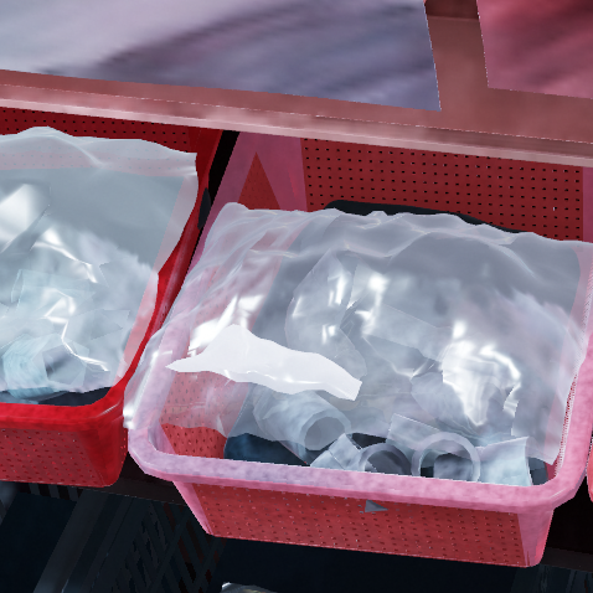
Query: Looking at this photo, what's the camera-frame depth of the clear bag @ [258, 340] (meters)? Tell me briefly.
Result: 1.17 m or so.
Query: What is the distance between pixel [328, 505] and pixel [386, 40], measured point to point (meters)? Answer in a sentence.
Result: The distance is about 0.39 m.
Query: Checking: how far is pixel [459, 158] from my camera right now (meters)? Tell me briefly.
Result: 1.42 m from the camera.
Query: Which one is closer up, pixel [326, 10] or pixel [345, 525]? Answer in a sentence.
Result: The nearer one is pixel [326, 10].
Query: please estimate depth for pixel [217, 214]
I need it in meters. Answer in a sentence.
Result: It's roughly 1.36 m from the lens.
